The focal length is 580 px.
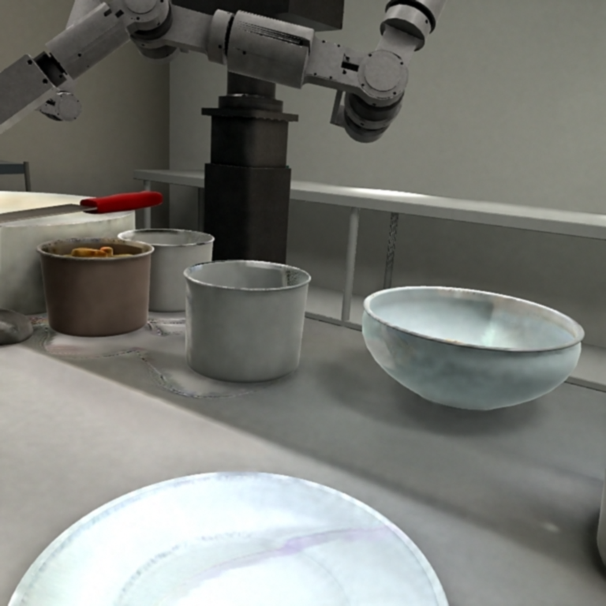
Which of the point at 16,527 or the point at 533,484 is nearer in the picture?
the point at 16,527

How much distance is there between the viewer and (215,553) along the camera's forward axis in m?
0.31

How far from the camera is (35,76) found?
2.060ft

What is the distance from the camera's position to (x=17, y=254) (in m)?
0.65

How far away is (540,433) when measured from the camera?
18.74 inches

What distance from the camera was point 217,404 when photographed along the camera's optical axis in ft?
1.60

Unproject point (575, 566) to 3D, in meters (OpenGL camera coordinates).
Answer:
(0.153, -0.148, -0.324)

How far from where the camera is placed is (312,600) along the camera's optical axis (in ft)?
0.93

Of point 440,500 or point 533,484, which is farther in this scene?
point 533,484

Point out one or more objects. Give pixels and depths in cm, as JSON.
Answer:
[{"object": "steel cup", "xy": [237, 336], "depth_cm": 51.5}]

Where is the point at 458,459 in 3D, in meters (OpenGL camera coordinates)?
(0.116, -0.116, -0.427)

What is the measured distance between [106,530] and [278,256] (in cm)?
99.0

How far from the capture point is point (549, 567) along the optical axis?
321 millimetres

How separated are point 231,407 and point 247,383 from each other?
0.05 meters

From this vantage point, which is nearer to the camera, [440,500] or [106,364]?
[440,500]

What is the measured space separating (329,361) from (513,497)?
0.832 feet

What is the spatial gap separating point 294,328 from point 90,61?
0.41 m

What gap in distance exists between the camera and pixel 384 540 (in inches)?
12.21
